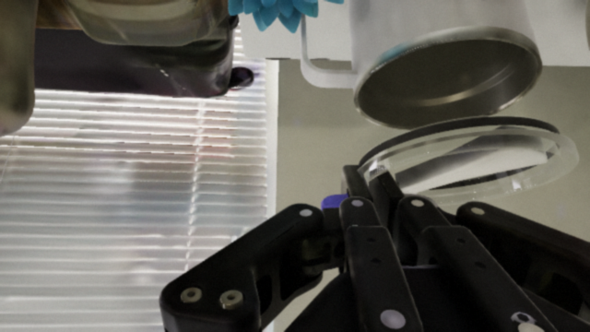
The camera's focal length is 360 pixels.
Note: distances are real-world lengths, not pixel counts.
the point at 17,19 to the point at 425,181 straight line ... 12 inches.
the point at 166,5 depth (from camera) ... 13 inches.
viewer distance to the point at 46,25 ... 14 inches.
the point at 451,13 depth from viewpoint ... 6 inches.
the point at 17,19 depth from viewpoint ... 11 inches.
